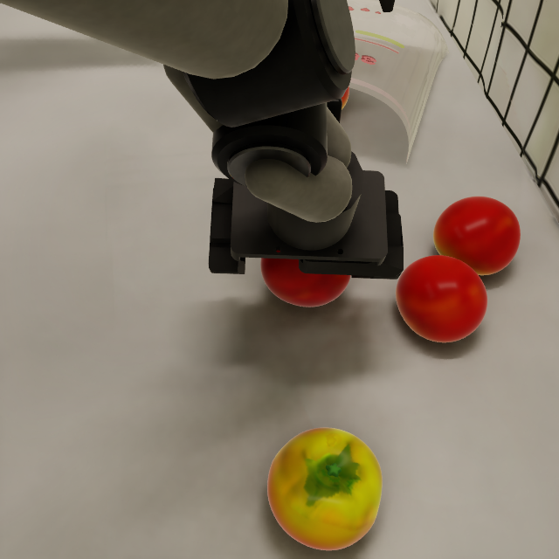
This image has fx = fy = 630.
Work out how far the tomato seen at (346, 484) is from the camera's viewpoint. No need to be exact. Tell me briefly.
The camera is 0.38 m from the tomato seen at (346, 484).
Give me the depth of the spot at pixel (141, 398). No need to be exact. Tell me briefly.
Maybe 0.47 m.
Roughly how far is the tomato seen at (346, 484) from the spot at pixel (221, 39) in the actual scene? No need to be exact. Tell me briefly.
Close to 0.28 m.
Where along the depth axis is the spot at pixel (320, 56), counting from the camera? No need to be exact. Tell me briefly.
About 0.24 m from the camera.
Estimate the camera's range to the spot at pixel (295, 150). No need to be exact. Tell me briefly.
0.30 m from the camera.
What's the depth to the spot at pixel (221, 39)? No need to be exact. Tell me briefly.
Roughly 0.20 m.
